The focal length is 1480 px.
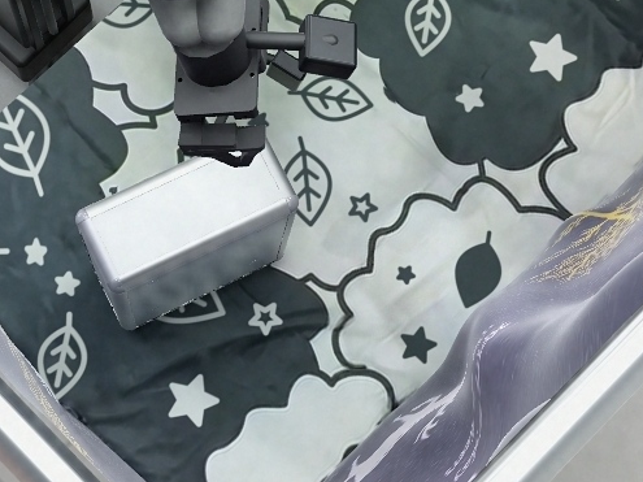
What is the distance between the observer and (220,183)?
150.7 cm

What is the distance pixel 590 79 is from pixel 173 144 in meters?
0.528

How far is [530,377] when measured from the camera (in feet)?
3.331

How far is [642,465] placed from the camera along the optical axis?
2.520m

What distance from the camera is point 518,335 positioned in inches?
44.42

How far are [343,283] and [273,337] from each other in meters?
0.107

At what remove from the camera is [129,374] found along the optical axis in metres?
1.745

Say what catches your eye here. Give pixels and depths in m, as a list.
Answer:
- silver metal mailbox (143, 226): 1.492 m

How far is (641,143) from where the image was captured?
185.4 cm

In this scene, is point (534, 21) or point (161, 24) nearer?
point (161, 24)

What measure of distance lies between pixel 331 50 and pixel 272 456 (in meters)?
0.736

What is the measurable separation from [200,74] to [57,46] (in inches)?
50.17

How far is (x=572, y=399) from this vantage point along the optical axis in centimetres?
57.8

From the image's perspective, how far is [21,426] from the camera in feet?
1.832

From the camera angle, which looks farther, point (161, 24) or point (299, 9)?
point (299, 9)

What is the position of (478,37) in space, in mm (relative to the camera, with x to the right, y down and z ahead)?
(197, -256, 1865)

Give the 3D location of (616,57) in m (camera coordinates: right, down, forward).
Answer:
(0.371, -0.230, 1.874)

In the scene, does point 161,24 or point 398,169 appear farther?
point 398,169
